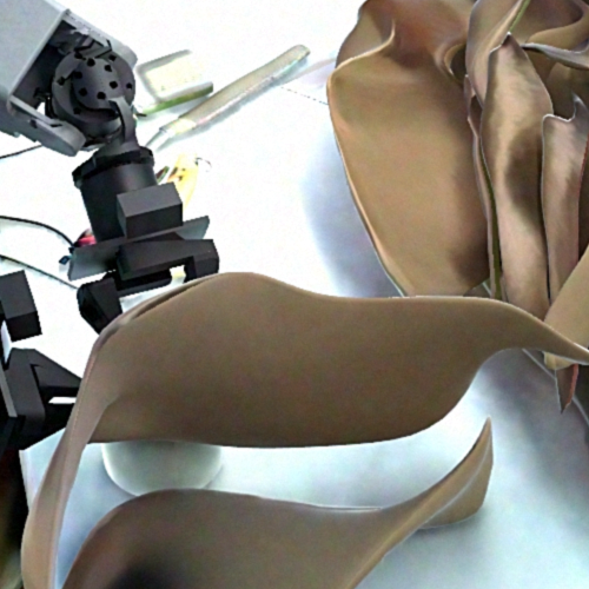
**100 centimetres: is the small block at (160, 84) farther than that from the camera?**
yes

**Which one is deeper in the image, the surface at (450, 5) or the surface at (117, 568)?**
the surface at (450, 5)

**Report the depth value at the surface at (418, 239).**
214 centimetres

